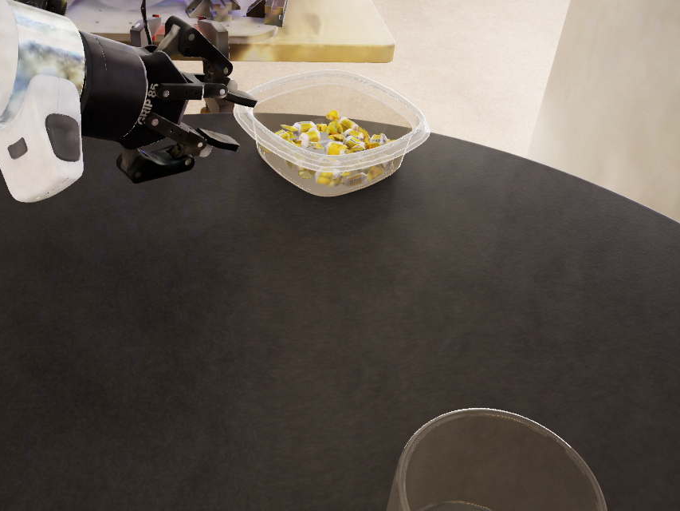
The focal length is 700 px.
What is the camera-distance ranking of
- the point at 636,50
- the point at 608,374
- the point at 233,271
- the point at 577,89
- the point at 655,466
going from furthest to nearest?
the point at 577,89
the point at 636,50
the point at 233,271
the point at 608,374
the point at 655,466

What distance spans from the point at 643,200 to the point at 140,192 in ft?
3.046

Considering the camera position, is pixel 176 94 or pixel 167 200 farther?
pixel 167 200

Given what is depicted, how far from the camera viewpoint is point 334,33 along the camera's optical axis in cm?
95.0

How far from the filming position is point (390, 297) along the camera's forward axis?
0.598 m

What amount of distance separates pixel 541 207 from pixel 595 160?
2.546 ft

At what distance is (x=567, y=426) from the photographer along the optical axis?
50.7 cm

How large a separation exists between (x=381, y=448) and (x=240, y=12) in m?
0.679

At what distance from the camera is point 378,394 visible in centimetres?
51.5

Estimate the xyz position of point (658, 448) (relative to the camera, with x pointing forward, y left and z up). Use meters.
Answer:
(0.498, -0.226, -0.137)

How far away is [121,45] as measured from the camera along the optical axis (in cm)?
52.8

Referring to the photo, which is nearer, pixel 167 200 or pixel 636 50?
pixel 167 200

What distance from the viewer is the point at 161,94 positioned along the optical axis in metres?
0.555

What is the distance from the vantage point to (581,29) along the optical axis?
4.830 ft

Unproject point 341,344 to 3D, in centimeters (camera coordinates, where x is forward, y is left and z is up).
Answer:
(55.1, -0.1, -7.0)

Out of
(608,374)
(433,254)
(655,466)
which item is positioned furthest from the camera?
(433,254)

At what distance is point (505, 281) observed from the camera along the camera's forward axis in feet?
2.059

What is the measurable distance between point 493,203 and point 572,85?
0.918 metres

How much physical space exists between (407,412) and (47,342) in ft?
0.893

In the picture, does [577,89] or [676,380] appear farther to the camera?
[577,89]

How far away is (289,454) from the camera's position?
469 mm

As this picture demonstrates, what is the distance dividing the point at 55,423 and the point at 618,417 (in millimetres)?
398

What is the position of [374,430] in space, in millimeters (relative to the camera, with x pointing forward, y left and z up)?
(490, -24, -122)
